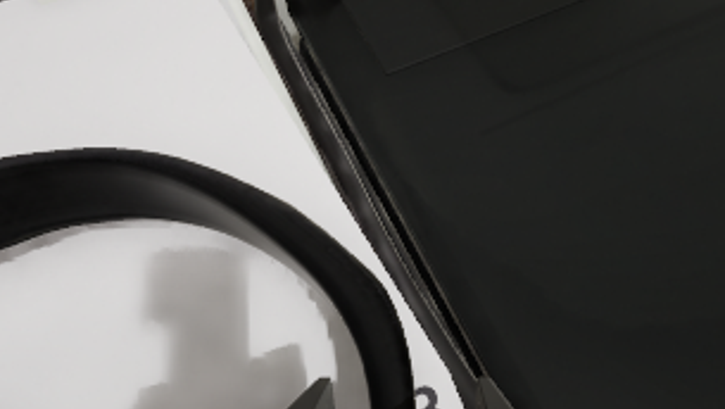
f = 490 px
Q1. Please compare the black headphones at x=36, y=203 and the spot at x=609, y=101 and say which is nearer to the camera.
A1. The black headphones at x=36, y=203 are closer.

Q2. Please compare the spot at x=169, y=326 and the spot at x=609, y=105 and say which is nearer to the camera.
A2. The spot at x=169, y=326 is closer.

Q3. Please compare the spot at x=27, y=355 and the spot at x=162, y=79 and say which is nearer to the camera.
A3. The spot at x=27, y=355 is closer.

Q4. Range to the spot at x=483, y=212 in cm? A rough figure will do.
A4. About 20 cm from the camera.

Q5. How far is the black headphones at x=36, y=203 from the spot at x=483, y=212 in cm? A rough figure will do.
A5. Around 16 cm.

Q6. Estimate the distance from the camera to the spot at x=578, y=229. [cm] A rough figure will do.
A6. That's 19 cm.

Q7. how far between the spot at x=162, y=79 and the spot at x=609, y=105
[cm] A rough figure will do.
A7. My estimate is 20 cm.

